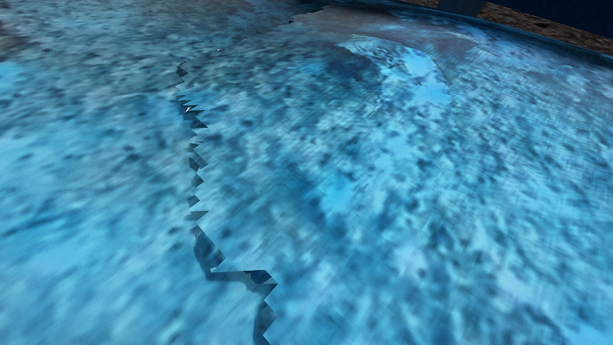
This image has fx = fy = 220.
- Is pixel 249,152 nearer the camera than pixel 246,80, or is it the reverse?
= pixel 249,152
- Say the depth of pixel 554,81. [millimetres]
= 119
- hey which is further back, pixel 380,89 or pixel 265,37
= pixel 265,37
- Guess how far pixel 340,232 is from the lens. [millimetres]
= 68
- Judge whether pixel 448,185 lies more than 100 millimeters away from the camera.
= no
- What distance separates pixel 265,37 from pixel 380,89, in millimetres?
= 86
